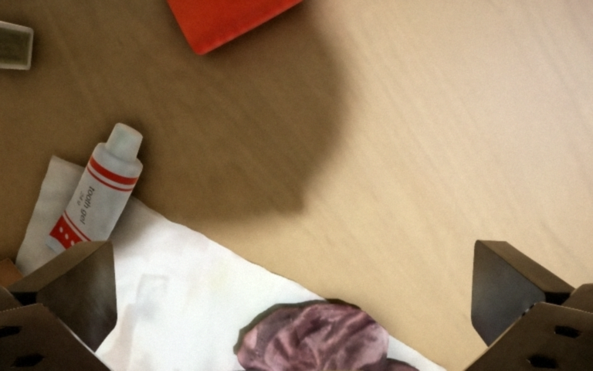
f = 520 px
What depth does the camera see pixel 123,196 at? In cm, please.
26.4 cm
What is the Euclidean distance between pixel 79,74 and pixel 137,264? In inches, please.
4.2 in
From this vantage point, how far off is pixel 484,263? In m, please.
0.117 m
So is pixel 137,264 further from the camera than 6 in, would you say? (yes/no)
yes
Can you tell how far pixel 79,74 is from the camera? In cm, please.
27.2 cm
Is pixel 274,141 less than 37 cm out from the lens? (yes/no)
yes
